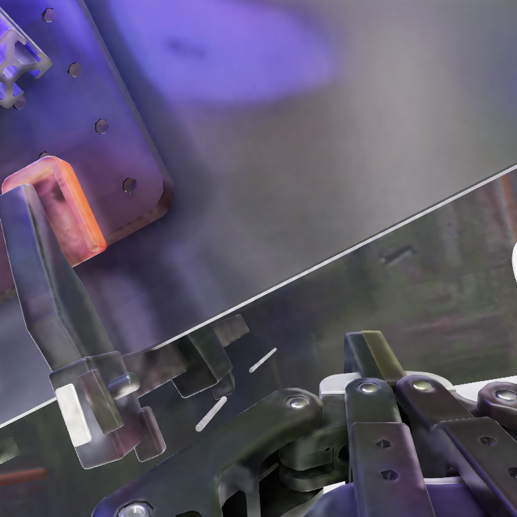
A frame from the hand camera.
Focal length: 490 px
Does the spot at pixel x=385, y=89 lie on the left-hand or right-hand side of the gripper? Right
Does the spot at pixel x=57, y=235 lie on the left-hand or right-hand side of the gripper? Left
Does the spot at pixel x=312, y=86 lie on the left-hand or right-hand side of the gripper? Left
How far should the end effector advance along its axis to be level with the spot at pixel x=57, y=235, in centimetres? 1.6 cm
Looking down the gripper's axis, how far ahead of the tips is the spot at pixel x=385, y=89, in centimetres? 3.4 cm
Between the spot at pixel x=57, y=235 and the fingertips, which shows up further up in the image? The spot at pixel x=57, y=235
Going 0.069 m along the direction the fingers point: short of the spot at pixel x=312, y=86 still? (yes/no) No
